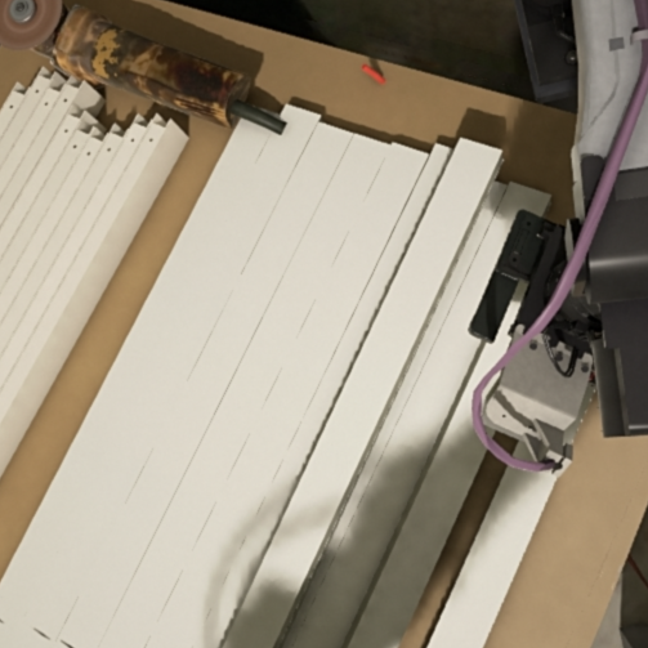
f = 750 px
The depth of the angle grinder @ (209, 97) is thirty-two inches.
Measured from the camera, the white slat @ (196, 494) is twenty-nine inches away.
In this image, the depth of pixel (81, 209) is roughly thirty-two inches.
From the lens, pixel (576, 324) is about nineteen inches away.
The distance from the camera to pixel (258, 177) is thirty-one inches.
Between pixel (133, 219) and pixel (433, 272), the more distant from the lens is pixel (133, 219).
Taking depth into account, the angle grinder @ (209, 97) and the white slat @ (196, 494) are sixteen inches apart.
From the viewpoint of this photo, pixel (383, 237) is twenty-nine inches away.
